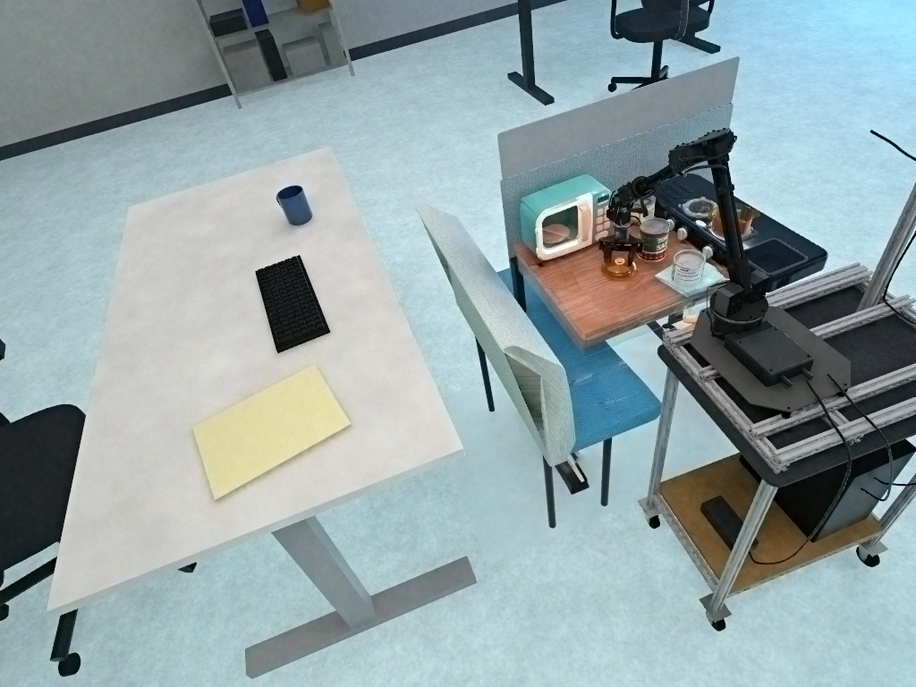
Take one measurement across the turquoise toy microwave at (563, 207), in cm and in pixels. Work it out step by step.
Physical size ≈ 17.3 cm
Edge pixels: (555, 185), (579, 249)
Apparent size = √((579 − 555)² + (249 − 185)²) = 68 px
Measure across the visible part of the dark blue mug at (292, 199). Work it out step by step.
Physical size ≈ 12.1 cm
Edge pixels: (286, 187), (304, 223)
Apparent size = √((304 − 286)² + (223 − 187)²) = 40 px
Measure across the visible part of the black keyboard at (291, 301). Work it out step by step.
Physical size ≈ 13.0 cm
Edge pixels: (265, 312), (314, 293)
Apparent size = √((314 − 265)² + (312 − 293)²) = 53 px
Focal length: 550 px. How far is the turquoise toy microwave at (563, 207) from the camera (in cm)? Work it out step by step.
Depth = focal length × physical size / apparent size = 550 × 17.3 / 68 = 139.9 cm
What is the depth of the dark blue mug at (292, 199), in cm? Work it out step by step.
Depth = focal length × physical size / apparent size = 550 × 12.1 / 40 = 166.4 cm
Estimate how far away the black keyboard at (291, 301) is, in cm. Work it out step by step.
Depth = focal length × physical size / apparent size = 550 × 13.0 / 53 = 134.9 cm
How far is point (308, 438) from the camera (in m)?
1.087
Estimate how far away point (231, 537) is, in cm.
96.8
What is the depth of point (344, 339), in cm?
129.0
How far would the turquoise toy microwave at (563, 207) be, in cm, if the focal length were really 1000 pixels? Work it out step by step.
Depth = focal length × physical size / apparent size = 1000 × 17.3 / 68 = 254.4 cm
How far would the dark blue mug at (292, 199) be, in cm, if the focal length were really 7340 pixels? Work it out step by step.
Depth = focal length × physical size / apparent size = 7340 × 12.1 / 40 = 2220.3 cm
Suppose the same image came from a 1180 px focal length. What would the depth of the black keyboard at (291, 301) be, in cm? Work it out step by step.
Depth = focal length × physical size / apparent size = 1180 × 13.0 / 53 = 289.4 cm
